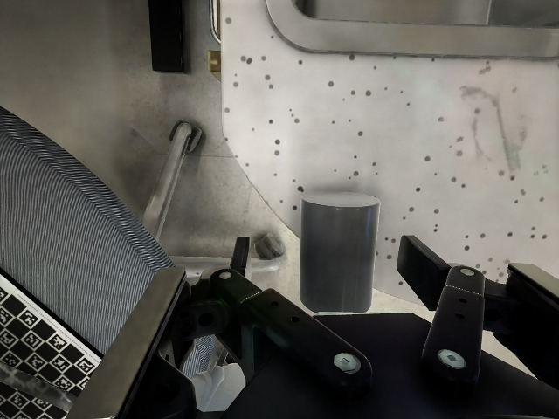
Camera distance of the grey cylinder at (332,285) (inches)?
Roughly 6.1 in

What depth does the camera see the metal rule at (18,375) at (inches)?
Roughly 13.4 in

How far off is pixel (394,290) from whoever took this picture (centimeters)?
Roughly 20.4 cm

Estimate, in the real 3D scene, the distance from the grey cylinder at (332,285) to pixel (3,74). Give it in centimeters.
Roughly 92.2 cm

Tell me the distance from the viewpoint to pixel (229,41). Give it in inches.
Roughly 6.5 in

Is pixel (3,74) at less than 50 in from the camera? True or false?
True

